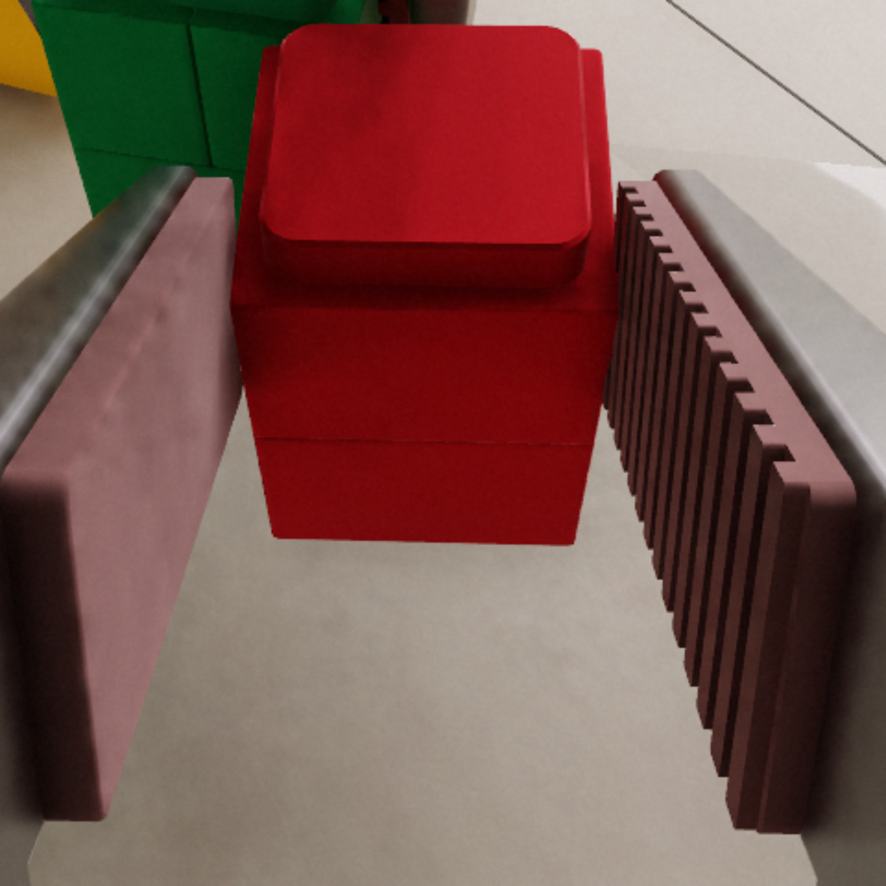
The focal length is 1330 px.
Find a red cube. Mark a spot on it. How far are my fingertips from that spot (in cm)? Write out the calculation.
Where the fingertips would meet: at (423, 293), depth ~ 11.2 cm
Red cube: at (484, 377), depth ~ 11.4 cm
Forward = object depth - fingertip depth = 11.4 - 11.2 = 0.2 cm
Right of the fingertips ~ 0.5 cm
Down from the fingertips ~ 0.7 cm
Straight-line distance = sqrt(forward**2 + right**2 + down**2) = sqrt(0.2**2 + 0.5**2 + 0.7**2) = 0.9 cm
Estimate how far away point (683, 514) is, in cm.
8.1
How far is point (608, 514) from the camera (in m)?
0.179
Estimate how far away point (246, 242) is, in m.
0.111
